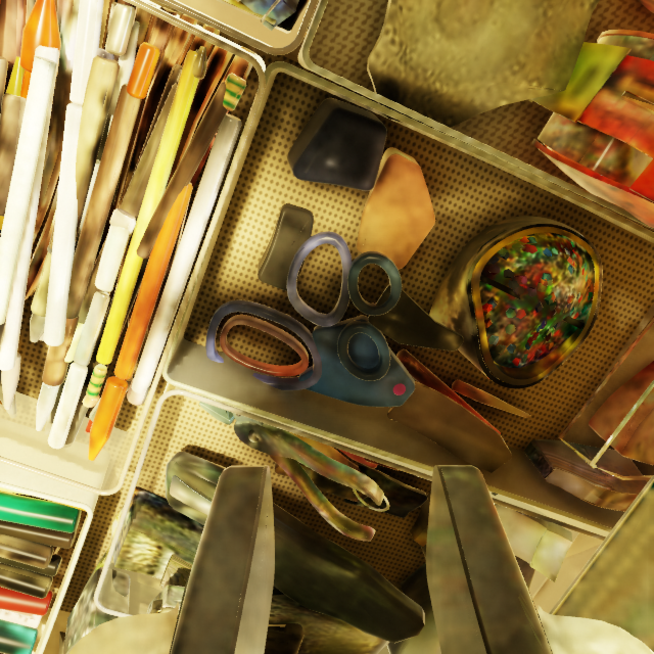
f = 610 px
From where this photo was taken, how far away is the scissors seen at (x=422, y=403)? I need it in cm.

33 cm from the camera.

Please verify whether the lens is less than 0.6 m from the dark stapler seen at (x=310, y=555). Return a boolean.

True

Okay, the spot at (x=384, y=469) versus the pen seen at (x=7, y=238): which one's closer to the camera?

The closer one is the pen seen at (x=7, y=238).

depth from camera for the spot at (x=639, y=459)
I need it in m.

That's 0.34 m.

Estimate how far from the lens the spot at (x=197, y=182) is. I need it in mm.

About 298 mm.

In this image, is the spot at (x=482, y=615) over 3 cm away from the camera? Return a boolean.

True

